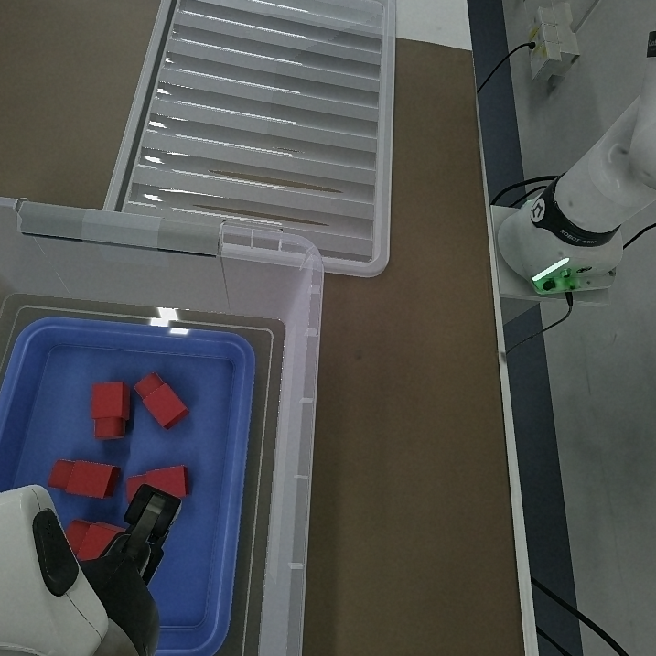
closer: the spot at pixel column 410, row 413 or the red block seen at column 156, row 402 = red block seen at column 156, row 402
excess range of the spot at pixel column 590, row 513 relative to the spot at pixel column 24, row 5 (millimeters) = 552
the spot at pixel column 550, row 509 distance from viewpoint (millimeters) = 1329
the red block seen at column 156, row 402 to the spot at pixel column 410, row 413 straight line (millimeters) = 308
